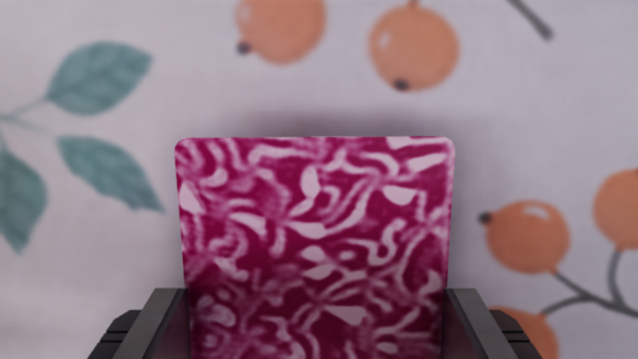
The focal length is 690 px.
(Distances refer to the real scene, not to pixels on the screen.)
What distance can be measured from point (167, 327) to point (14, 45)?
8.1cm

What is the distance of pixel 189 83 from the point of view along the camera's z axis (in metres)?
0.17

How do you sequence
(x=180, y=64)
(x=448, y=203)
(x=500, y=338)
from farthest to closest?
(x=180, y=64)
(x=448, y=203)
(x=500, y=338)

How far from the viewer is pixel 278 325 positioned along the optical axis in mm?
152

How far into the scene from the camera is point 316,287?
0.15m

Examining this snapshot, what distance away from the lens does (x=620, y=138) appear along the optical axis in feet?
0.56

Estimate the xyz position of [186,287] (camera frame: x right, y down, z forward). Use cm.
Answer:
(-2.8, 2.3, 14.8)

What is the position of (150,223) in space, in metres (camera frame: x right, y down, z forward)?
(-0.042, 0.011, 0.173)

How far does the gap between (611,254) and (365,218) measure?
7.2 cm

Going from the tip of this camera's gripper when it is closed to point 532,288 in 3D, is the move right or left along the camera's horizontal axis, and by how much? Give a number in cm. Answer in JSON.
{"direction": "right", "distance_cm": 5.6}

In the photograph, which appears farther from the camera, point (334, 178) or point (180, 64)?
point (180, 64)

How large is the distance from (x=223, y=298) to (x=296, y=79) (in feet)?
0.18

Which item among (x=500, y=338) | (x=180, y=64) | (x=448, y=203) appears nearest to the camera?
(x=500, y=338)

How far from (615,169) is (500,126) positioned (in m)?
0.03

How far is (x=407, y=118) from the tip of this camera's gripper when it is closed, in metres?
0.06

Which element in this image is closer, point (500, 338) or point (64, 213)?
point (500, 338)

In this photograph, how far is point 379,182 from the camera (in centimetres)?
14.2

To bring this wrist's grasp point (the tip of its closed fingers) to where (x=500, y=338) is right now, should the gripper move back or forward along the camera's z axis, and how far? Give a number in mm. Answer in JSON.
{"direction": "back", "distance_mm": 27}

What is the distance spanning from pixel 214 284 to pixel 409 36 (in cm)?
7.3

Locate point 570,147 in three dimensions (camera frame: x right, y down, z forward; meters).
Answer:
(0.062, -0.008, 0.170)

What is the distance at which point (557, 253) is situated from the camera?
0.18 m

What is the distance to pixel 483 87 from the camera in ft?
0.55

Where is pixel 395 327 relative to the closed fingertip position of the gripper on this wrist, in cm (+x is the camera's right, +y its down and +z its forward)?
(1.8, -0.1, 0.1)

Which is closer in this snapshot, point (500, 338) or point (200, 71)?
point (500, 338)

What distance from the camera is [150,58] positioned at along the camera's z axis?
6.46 inches

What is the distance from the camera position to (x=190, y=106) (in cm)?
16.7

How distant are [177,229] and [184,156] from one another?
0.04m
